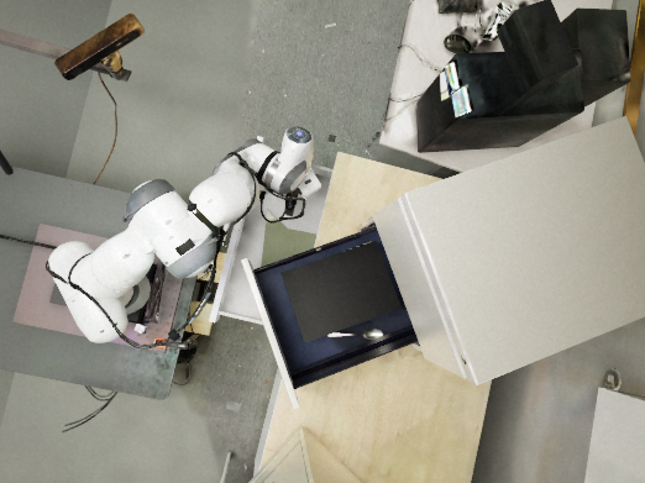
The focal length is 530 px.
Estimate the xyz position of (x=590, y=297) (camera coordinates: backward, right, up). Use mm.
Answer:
(-1008, 509, -106)

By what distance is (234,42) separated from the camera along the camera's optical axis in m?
2.576

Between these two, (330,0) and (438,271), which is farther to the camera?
(330,0)

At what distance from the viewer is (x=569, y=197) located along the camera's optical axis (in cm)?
102.0

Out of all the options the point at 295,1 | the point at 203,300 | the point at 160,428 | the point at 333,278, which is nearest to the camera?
the point at 203,300

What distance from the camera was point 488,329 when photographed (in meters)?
0.984

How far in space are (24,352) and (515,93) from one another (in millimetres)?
1628

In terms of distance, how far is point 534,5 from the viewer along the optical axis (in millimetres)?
1383

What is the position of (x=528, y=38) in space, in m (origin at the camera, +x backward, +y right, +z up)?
(-1.374, 0.536, 0.527)

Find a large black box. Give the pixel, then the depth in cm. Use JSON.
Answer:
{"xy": [449, 119], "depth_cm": 153.3}

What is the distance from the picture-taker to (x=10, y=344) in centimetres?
159.4

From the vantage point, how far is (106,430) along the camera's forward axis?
2381mm

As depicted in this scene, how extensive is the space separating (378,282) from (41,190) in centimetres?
106.9

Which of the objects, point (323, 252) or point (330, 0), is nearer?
point (323, 252)

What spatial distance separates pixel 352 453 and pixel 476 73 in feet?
3.844

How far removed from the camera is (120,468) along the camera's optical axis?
93.46 inches

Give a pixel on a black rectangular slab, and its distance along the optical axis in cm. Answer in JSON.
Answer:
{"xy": [354, 288], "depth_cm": 150.2}

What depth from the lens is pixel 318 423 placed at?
1.607 metres

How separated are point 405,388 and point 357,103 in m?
1.499
